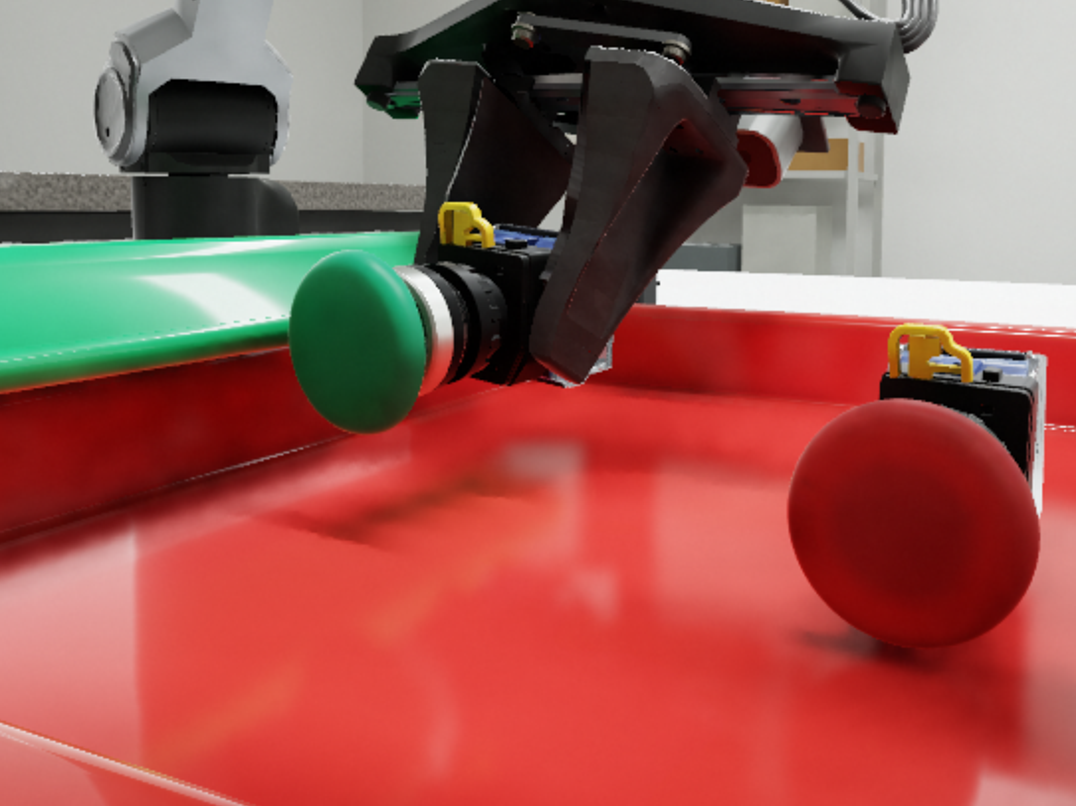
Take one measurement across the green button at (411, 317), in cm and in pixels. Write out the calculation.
Physical size ~ 5.5 cm
Edge pixels: (289, 348), (542, 286)
Size in pixels = sqrt((542 - 289)**2 + (348 - 286)**2) = 260 px
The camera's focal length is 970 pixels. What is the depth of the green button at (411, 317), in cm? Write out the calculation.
Distance = focal length * physical size / size in pixels = 970 * 5.5 / 260 = 20.5 cm
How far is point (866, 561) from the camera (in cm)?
14.5
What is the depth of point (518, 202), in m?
0.26
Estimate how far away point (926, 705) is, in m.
0.13
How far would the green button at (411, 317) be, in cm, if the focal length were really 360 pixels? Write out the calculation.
Distance = focal length * physical size / size in pixels = 360 * 5.5 / 260 = 7.6 cm
